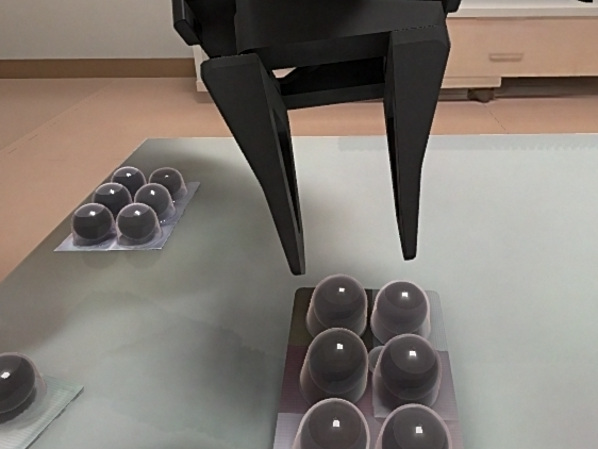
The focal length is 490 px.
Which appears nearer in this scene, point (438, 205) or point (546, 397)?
point (546, 397)

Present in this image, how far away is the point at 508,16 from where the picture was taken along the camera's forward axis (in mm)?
1671

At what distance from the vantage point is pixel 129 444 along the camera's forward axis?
21.5 centimetres

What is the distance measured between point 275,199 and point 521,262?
0.621 ft

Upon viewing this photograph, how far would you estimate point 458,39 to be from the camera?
1738mm

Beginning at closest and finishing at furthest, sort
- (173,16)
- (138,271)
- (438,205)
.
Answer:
(173,16) → (138,271) → (438,205)

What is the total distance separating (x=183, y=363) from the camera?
0.814 ft

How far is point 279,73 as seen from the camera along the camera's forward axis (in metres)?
1.957

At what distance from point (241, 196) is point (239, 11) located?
0.759 feet

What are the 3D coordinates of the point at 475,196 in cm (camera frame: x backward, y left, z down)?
(-36.3, -13.5, -2.2)

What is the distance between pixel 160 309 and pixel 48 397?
6.2 centimetres

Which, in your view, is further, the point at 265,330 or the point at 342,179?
the point at 342,179

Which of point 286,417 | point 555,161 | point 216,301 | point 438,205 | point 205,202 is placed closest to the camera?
point 286,417

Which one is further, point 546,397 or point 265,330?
point 265,330

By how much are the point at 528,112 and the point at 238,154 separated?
1.603 m

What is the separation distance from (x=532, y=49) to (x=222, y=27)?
189.8 centimetres

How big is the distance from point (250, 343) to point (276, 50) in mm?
149

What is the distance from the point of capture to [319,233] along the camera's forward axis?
13.14 inches

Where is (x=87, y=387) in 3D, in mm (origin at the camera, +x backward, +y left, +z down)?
(-241, 91, 69)

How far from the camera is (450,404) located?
0.194 meters

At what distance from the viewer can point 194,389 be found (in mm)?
234

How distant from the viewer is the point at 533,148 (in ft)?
1.417

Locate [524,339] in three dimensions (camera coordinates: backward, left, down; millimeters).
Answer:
(-239, -111, 56)
